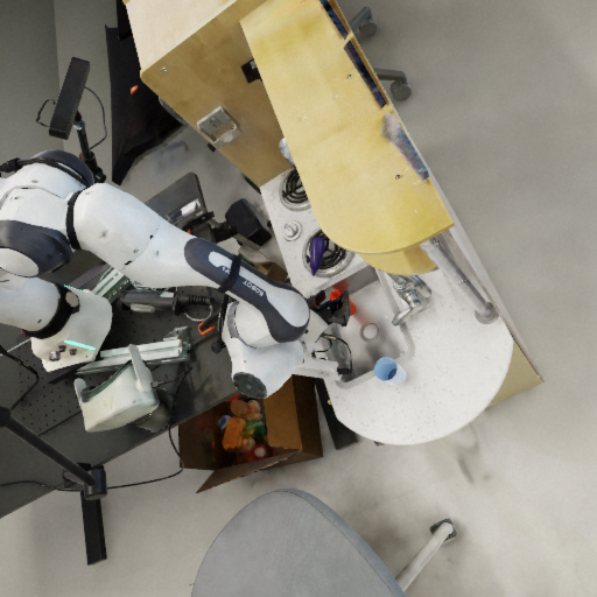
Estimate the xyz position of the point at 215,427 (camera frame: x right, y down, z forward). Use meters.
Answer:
(-0.263, 0.407, 1.882)

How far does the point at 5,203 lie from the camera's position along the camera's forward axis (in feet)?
2.925

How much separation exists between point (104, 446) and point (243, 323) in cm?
53.4

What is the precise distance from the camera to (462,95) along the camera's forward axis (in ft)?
6.624

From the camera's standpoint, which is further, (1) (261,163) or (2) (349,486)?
(2) (349,486)

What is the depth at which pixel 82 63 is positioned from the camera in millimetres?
1138

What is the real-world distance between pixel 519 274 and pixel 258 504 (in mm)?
973

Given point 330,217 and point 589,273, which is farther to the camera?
point 589,273

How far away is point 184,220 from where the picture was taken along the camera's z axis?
4.725ft

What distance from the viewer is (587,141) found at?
175.7 cm

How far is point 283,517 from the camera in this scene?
1.330m

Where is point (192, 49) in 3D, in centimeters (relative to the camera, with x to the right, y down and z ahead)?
(-20.6, -48.6, 116.6)

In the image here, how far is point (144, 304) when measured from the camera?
4.413ft

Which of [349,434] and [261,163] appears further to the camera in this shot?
[349,434]

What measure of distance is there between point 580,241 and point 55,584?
210.8cm

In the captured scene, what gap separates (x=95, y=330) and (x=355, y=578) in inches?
30.18

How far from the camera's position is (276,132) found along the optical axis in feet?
4.623
